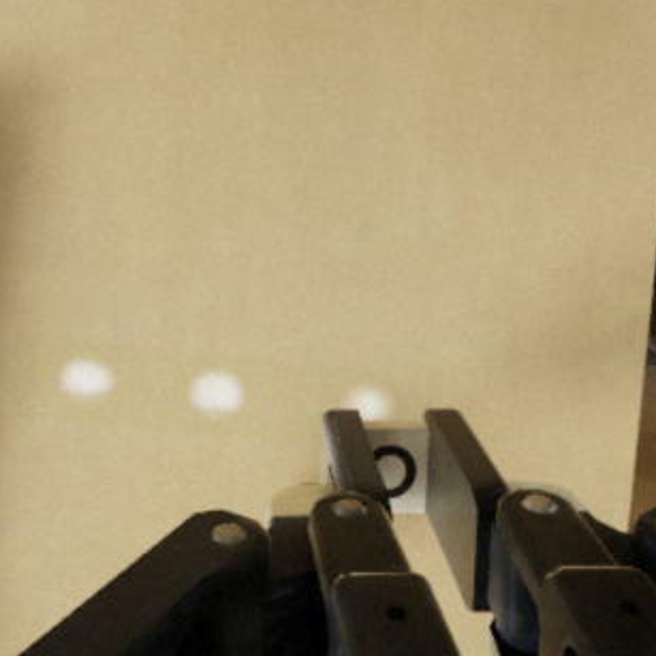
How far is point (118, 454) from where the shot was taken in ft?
0.66

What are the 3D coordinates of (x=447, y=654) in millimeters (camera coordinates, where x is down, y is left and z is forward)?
(34, -12, 89)

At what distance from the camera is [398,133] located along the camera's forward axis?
0.18 metres

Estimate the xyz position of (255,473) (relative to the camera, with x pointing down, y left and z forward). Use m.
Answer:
(0.036, 0.019, 0.207)

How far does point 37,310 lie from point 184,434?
4.8 centimetres

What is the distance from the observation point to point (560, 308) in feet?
0.67

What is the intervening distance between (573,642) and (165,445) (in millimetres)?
124

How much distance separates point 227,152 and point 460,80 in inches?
2.24

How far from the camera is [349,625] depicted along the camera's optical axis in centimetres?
9.4

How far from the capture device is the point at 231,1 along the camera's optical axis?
171 millimetres

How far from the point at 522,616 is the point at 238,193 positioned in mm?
106

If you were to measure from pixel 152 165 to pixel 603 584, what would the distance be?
127 mm

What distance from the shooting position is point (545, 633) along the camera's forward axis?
0.11 m

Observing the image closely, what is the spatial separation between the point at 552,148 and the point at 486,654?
0.14 meters

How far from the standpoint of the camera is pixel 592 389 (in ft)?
0.69

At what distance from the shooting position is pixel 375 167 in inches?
7.34

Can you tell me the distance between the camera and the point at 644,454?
1.09 metres

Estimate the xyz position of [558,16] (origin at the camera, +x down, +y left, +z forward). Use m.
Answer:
(-0.073, -0.053, 0.181)
